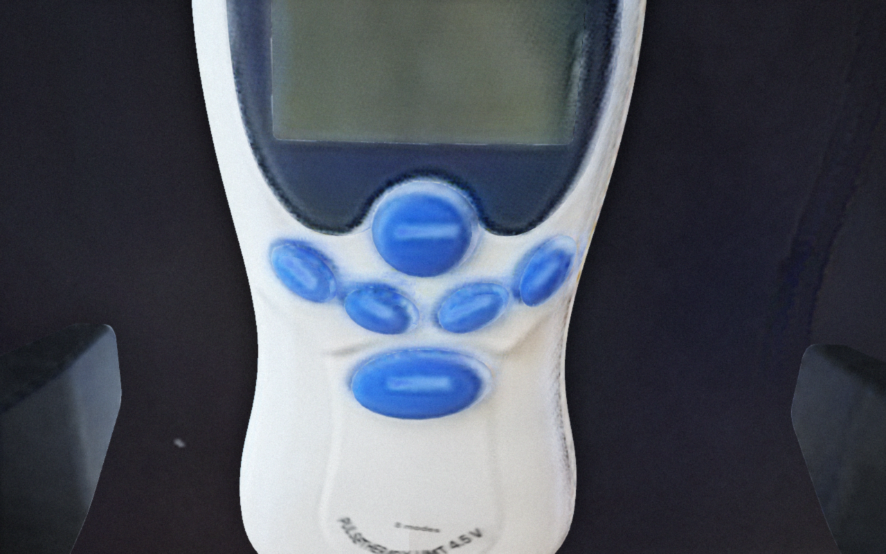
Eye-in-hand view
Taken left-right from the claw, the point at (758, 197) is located 5.8 cm to the right.
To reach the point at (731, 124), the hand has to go right.
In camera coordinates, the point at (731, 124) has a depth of 17.1 cm.
